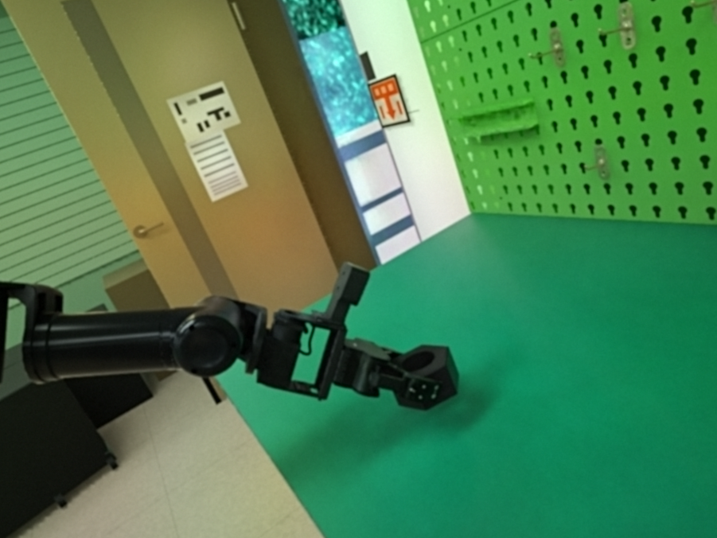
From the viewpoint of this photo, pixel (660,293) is 781 mm away.
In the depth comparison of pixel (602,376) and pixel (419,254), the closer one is pixel (602,376).
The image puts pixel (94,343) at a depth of 555 mm.
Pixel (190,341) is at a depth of 557 mm.
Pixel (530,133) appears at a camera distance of 1166 mm.
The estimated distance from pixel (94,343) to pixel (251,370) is 178 mm.
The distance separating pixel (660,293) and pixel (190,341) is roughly 711 mm.
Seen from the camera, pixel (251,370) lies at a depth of 600 mm.
